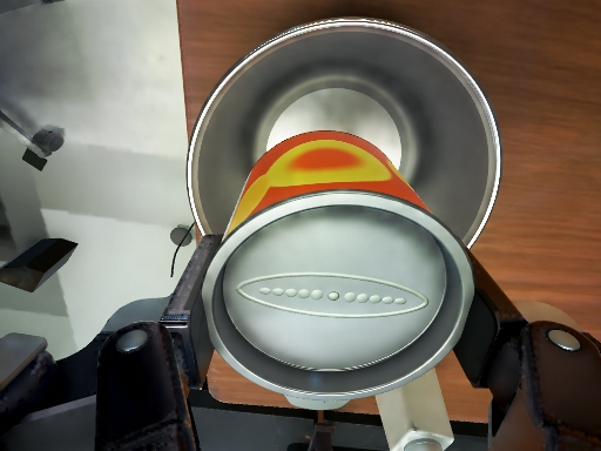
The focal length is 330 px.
> Next, the distance between the point at (265,281) and the point at (261,27).
a) 11.7cm b) 6.2cm
a) 11.7cm
> distance from camera to the point at (261,27)?
a) 14.2cm b) 9.7cm
a) 14.2cm
> Looking at this photo, would you say the point at (265,281) is nearer to the camera than the point at (411,165)?
a) Yes b) No
a) Yes
> How far away does the point at (535,414) sit from the point where this was shot?
a) 2.2cm b) 1.0cm c) 4.7cm
c) 4.7cm
> Report the point-to-point distance between the point at (544,12) and the point at (237,74).
a) 26.3cm b) 6.7cm c) 52.3cm d) 13.3cm
d) 13.3cm
> Please report the distance between the lens and the point at (549,46).
a) 64.0cm b) 30.2cm c) 14.3cm
c) 14.3cm
> What's the distance to the point at (237,74) from the camera position?
a) 6.2cm b) 3.7cm c) 10.6cm
c) 10.6cm
